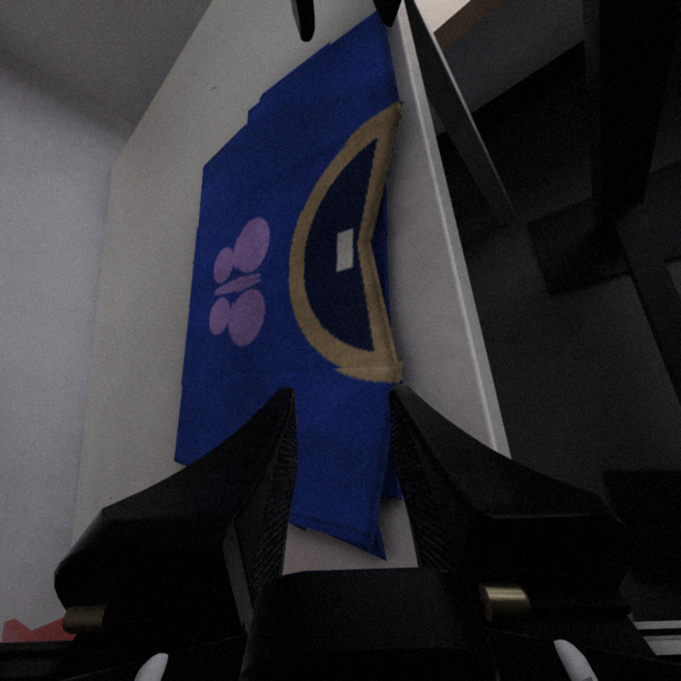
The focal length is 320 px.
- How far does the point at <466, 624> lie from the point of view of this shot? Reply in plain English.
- The photo places the point at <466, 624> at a depth of 1.0 in.
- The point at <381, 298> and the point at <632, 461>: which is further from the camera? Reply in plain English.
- Between the point at <381, 298> and the point at <632, 461>, the greater distance from the camera belongs to the point at <632, 461>.
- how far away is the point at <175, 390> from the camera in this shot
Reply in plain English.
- The estimated depth of the point at <175, 390> from the camera is 12.5 in.
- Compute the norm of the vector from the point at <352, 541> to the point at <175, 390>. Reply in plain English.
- The actual distance between the point at <352, 541> and the point at <175, 390> is close to 9.4 in.
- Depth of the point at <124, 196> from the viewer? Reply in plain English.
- The photo places the point at <124, 196> at a depth of 21.2 in.
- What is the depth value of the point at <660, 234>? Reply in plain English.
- The point at <660, 234> sits 25.9 in from the camera.
